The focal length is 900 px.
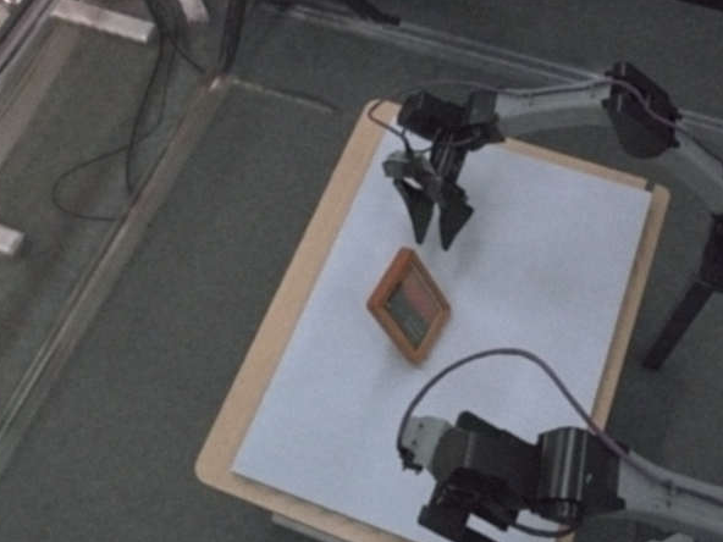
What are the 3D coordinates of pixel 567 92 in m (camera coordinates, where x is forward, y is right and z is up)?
(1.318, 0.306, 0.266)

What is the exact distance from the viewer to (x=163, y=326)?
7.189 ft

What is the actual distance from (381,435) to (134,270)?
1.05m

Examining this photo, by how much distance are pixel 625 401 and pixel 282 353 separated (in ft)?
3.02

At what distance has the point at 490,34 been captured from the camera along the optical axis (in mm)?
2557

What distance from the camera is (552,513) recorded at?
2.752 feet

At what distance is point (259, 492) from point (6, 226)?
1.27 meters

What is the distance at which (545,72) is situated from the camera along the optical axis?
2.45 metres

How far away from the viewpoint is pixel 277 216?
231.6cm

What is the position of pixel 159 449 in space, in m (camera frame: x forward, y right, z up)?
(2.054, -0.456, -0.404)

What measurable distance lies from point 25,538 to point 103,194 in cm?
87.3

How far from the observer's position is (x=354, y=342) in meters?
1.51

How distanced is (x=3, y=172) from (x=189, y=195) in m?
0.51

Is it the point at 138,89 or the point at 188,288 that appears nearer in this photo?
the point at 188,288

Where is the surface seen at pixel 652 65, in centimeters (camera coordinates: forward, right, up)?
(248.2, 81.8, 57.8)

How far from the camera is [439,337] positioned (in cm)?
150.9

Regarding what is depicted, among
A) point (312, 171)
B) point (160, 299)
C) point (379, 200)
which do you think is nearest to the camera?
point (379, 200)

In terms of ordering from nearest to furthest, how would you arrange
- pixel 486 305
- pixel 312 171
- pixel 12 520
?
pixel 486 305, pixel 12 520, pixel 312 171

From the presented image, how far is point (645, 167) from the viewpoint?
2.33 m

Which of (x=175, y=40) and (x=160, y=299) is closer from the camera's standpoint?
(x=160, y=299)

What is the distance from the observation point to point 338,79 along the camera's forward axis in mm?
2507

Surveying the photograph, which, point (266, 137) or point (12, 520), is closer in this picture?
point (12, 520)

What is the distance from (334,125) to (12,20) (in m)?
0.97
